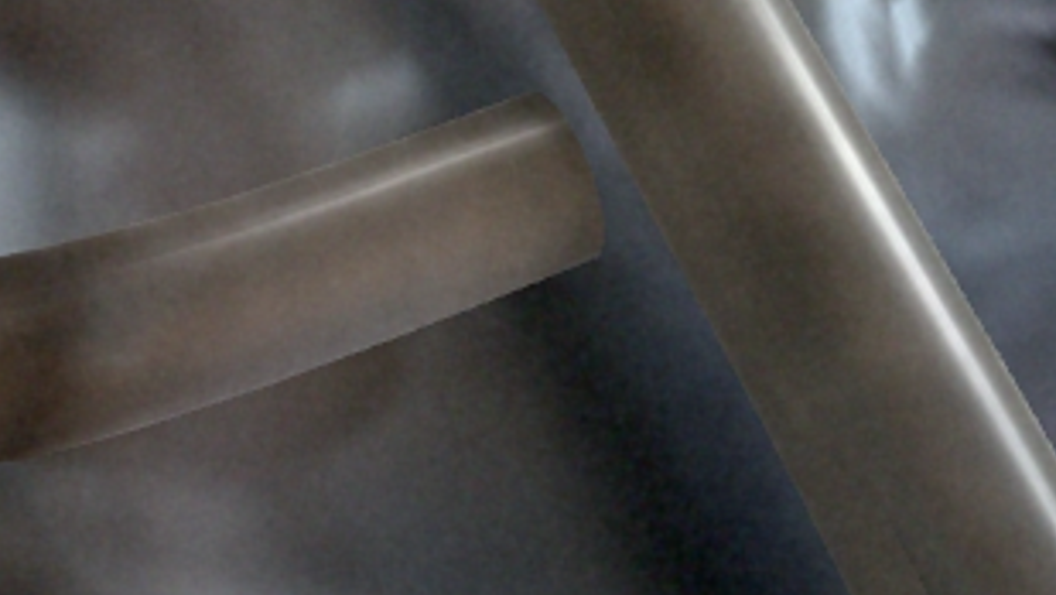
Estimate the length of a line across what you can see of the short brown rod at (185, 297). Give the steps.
True span ≈ 3.5 cm
Edge pixels: (162, 215), (216, 402)
Span in the image = √((216 − 162)² + (402 − 215)²) = 195 px
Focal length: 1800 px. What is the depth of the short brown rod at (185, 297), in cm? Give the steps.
Distance from the camera = focal length × true span / span in the image = 1800 × 3.5 / 195 = 32.3 cm
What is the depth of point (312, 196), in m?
0.329
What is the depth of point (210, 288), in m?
0.313
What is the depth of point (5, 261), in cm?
30.8
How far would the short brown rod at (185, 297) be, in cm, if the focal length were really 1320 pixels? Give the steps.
Distance from the camera = focal length × true span / span in the image = 1320 × 3.5 / 195 = 23.7 cm
